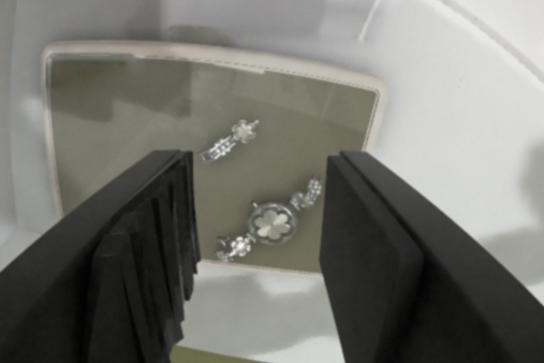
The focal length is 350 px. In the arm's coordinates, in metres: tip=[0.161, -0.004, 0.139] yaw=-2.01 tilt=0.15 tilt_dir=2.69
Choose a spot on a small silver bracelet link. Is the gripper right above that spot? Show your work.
Small silver bracelet link: at (244, 135)
Where the gripper would land: (262, 105)
Gap right in the picture ≈ -0.008 m
Gap up in the picture ≈ -0.015 m
Picture right, in the arm's axes = (cos(yaw), sin(yaw)) = (cos(-2.01), sin(-2.01)) = (-0.425, -0.905)
Picture up, in the arm's axes = (-sin(yaw), cos(yaw)) = (0.905, -0.425)
Move = gap right × picture right + gap up × picture up = -0.008 × (-0.425, -0.905) + (-0.015) × (0.905, -0.425) = (-0.010, 0.014) m
Goal = tip + move = (0.161, -0.004) + (-0.010, 0.014) = (0.151, 0.010) m
Length of the move = √((-0.010)² + 0.014²) = 0.017 m
Lined up (within 0.02 m)? 0.017 < 0.02, so yes
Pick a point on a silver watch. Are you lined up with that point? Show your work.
Silver watch: at (269, 216)
Where the gripper would land: (262, 105)
Gap right in the picture ≈ 0.005 m
Gap up in the picture ≈ -0.061 m
Picture right, in the arm's axes = (cos(yaw), sin(yaw)) = (cos(-2.01), sin(-2.01)) = (-0.425, -0.905)
Picture up, in the arm's axes = (-sin(yaw), cos(yaw)) = (0.905, -0.425)
Move = gap right × picture right + gap up × picture up = 0.005 × (-0.425, -0.905) + (-0.061) × (0.905, -0.425) = (-0.057, 0.021) m
Goal = tip + move = (0.161, -0.004) + (-0.057, 0.021) = (0.104, 0.017) m
Length of the move = √((-0.057)² + 0.021²) = 0.061 m
Lined up (within 0.02 m)? 0.061 ≥ 0.02, so no
